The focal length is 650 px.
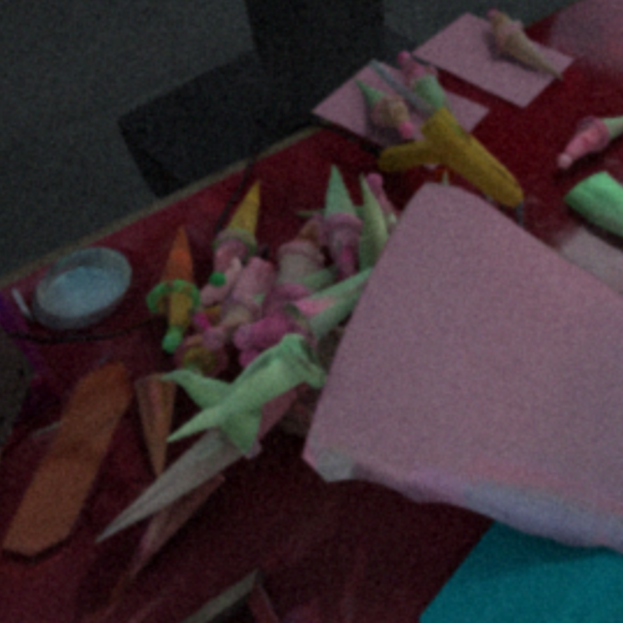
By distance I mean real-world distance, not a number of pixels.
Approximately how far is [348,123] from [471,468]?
378 mm

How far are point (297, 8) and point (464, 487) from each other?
664 millimetres

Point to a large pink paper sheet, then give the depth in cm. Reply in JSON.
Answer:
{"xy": [431, 376], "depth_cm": 39.7}

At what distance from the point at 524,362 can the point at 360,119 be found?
1.066 ft

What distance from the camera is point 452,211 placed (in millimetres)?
461

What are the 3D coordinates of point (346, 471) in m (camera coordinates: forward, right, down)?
(0.371, 0.022, 0.085)

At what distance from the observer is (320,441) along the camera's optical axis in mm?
378

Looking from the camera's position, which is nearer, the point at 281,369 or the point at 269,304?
the point at 281,369

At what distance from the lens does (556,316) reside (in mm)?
439

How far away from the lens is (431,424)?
0.386 m

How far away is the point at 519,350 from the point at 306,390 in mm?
142

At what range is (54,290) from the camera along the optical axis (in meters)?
0.571

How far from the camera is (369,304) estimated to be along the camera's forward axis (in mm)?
413

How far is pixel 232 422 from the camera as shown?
387 mm

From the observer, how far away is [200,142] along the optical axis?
1102 mm

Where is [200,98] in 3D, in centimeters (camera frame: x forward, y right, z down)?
(116.5, -18.6, -37.6)
